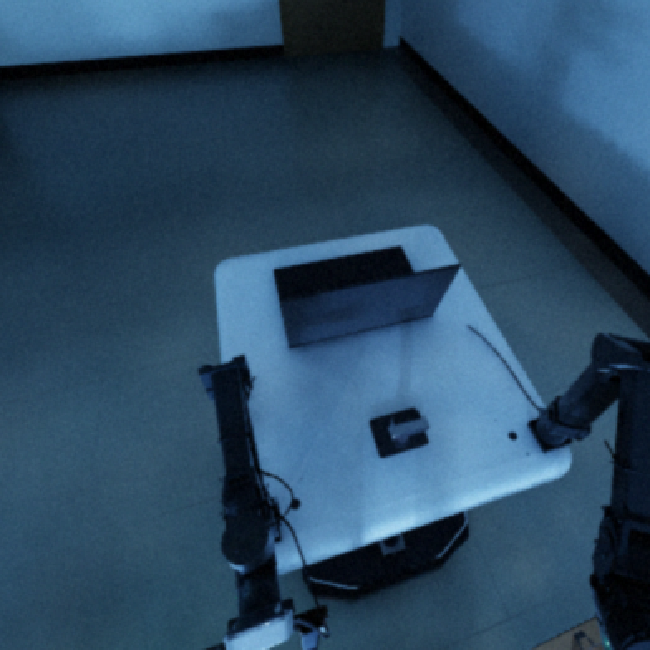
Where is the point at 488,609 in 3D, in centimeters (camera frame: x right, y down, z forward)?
(50.5, 83.1, 144.0)

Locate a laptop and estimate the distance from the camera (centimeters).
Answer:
(324, 286), 120.7 centimeters

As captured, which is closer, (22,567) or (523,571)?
(523,571)

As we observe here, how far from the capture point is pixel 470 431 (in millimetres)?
977

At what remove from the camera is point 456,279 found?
1227 mm

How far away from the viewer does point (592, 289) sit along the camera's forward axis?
213.0 centimetres

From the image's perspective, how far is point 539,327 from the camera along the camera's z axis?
2015 mm

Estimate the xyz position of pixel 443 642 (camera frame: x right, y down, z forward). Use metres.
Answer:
(0.356, 0.887, 1.408)

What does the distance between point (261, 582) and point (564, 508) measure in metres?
1.31

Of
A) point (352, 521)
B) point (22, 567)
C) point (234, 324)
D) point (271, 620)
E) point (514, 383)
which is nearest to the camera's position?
point (271, 620)

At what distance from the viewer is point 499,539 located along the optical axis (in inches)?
60.60

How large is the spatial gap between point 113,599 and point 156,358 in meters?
0.83

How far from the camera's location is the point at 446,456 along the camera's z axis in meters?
0.95

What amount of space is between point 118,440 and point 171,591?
1.850 feet

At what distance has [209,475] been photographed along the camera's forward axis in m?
1.74

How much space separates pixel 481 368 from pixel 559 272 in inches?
58.58

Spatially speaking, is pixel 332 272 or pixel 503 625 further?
pixel 503 625

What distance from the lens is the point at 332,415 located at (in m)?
1.02
